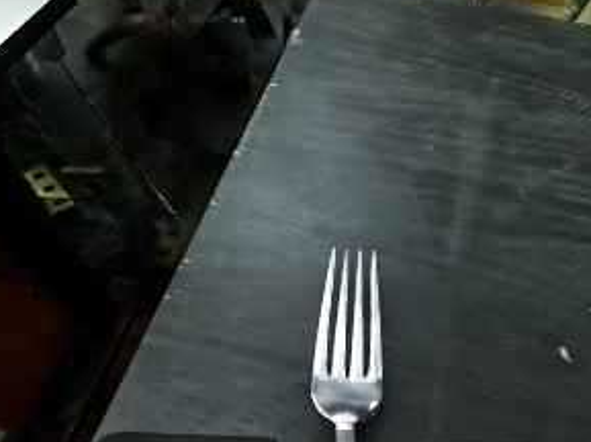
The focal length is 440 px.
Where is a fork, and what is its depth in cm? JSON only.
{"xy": [348, 393], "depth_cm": 16.8}
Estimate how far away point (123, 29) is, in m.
1.56
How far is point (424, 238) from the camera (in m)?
0.23
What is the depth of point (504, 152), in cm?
26.5
